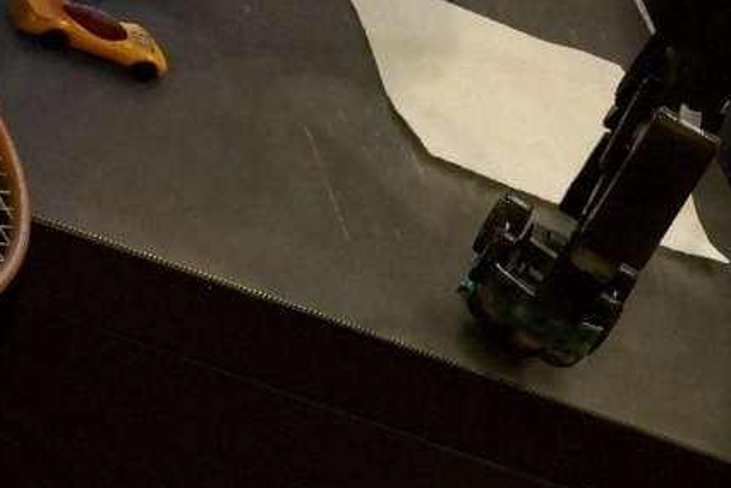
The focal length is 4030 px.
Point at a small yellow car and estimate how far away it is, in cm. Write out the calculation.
Location: (52, 24)
Edges: (10, 1), (166, 69)
Size in the image = √((166 − 10)² + (69 − 1)²) = 170 px
Physical size ≈ 7.0 cm
Distance = focal length × physical size ÷ size in the image = 4030 × 7.0 ÷ 170 = 165.9 cm
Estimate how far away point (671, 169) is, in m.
1.521
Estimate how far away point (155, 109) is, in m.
1.634
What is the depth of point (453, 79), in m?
1.821
